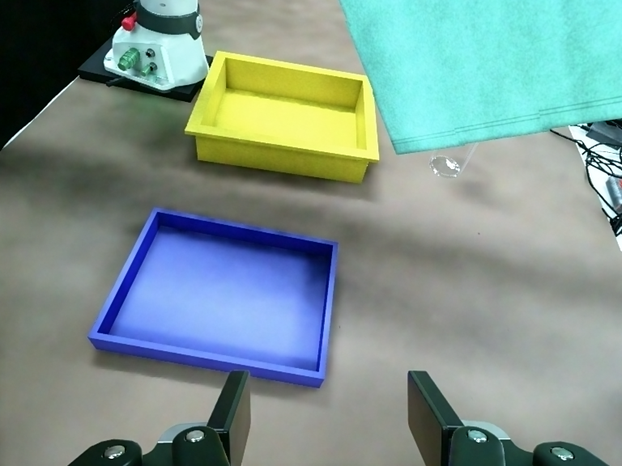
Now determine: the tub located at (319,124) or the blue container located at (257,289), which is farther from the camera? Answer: The tub
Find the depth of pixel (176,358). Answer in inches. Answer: 20.1in
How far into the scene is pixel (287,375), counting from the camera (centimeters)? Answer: 51.0cm
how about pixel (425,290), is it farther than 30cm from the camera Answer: Yes
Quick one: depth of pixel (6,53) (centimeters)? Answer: 67.3cm
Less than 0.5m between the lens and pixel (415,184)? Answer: No
